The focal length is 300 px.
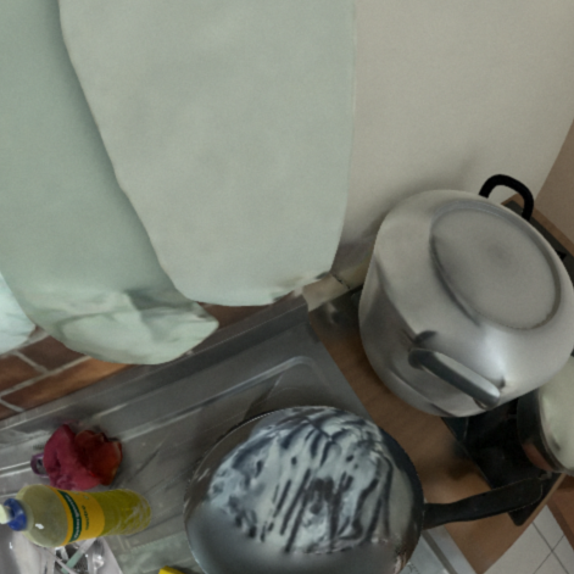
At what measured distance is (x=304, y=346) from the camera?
1.326 ft

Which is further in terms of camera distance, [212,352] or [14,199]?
[212,352]

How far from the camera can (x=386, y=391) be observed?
39.1 centimetres

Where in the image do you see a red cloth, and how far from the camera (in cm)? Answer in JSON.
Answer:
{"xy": [83, 462], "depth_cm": 28.5}

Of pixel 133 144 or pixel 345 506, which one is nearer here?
pixel 133 144

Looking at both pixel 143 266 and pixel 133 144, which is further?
pixel 143 266

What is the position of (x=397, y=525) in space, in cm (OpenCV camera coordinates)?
(12.2, 26.7, 24.4)

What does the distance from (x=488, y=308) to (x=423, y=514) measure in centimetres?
21.2

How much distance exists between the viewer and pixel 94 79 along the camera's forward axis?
6.1 centimetres

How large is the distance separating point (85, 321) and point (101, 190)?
8.5 centimetres

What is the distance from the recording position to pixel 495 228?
0.295 meters

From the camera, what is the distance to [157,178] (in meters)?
0.100

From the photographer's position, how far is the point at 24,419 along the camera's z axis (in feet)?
0.930

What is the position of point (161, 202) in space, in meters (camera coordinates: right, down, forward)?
(-0.049, -0.033, 0.107)

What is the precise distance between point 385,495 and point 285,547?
13.0cm

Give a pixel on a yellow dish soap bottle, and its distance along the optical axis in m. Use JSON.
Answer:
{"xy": [62, 525], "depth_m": 0.130}

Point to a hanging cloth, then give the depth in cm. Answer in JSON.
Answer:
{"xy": [228, 126], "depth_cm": 9.7}

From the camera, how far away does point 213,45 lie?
0.232 feet

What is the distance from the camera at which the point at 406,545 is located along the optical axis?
21.0cm

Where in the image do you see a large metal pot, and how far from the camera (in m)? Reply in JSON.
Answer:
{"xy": [462, 308], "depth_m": 0.233}

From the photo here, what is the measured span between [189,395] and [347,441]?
8.22 inches

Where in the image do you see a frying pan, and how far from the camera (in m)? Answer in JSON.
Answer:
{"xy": [258, 522], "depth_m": 0.274}
